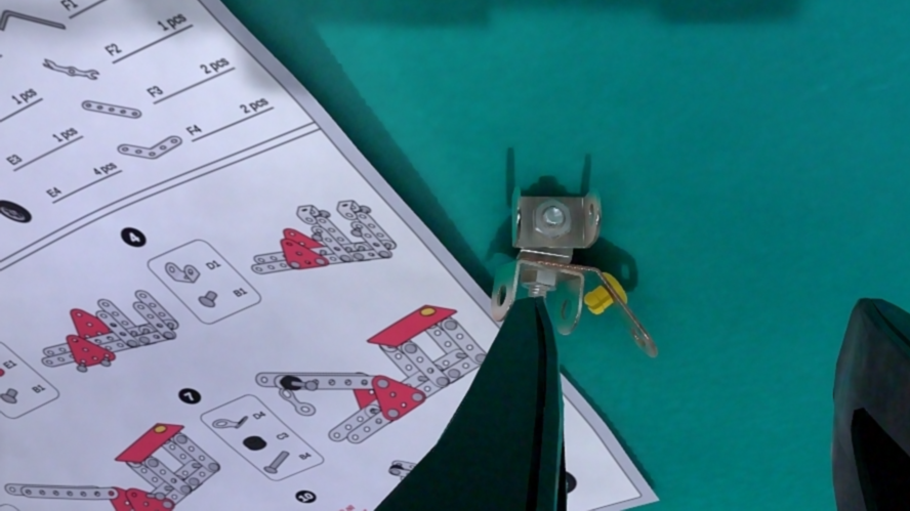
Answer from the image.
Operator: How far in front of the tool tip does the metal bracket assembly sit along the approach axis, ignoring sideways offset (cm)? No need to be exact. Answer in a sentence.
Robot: To be level with the metal bracket assembly, the gripper must still advance 5 centimeters.
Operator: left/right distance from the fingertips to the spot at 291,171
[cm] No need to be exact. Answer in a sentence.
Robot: The side offset from the fingertips to the spot at 291,171 works out to 6 centimeters to the left.
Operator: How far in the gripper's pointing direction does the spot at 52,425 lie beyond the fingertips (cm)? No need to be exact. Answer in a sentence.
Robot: The approach-axis offset between the TCP and the spot at 52,425 is 6 centimeters.
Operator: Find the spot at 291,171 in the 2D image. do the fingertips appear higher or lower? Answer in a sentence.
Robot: The fingertips are lower in the 2D image.
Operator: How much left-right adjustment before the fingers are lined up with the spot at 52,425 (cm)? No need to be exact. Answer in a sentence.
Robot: Measured sideways from the fingers, the position of the spot at 52,425 is 12 centimeters to the left.
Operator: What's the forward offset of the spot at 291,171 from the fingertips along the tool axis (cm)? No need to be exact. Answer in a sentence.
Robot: Only counting the approach direction, the spot at 291,171 is forward of the fingertip plane by 5 centimeters.
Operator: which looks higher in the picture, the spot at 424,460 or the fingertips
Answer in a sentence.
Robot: In the picture, the fingertips appear higher than the spot at 424,460.
